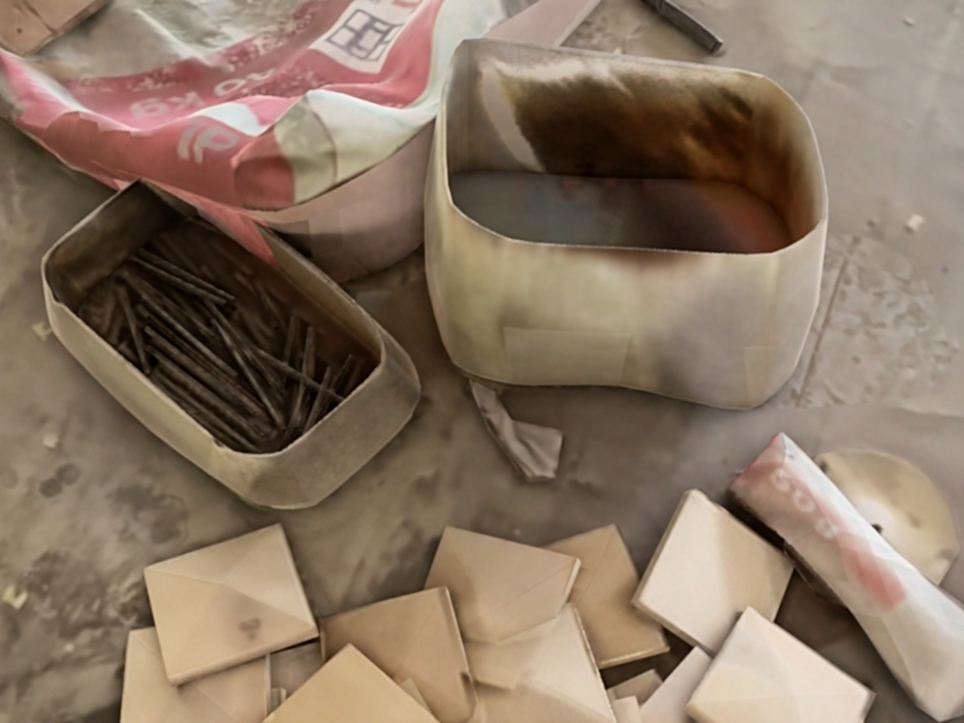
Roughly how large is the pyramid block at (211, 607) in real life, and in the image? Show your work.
Physical size: about 6.9 cm
Opposite edges: (156, 627), (300, 578)
Apparent size = sqrt((300 - 156)^2 + (627 - 578)^2) = 152 px
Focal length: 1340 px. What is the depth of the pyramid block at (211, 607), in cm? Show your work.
Distance = focal length * physical size / apparent size = 1340 * 6.9 / 152 = 60.8 cm
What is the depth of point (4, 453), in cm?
67.3
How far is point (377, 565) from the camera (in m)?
0.655
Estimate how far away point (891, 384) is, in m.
0.710
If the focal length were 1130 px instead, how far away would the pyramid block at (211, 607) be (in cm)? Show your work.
Distance = focal length * physical size / apparent size = 1130 * 6.9 / 152 = 51.3 cm
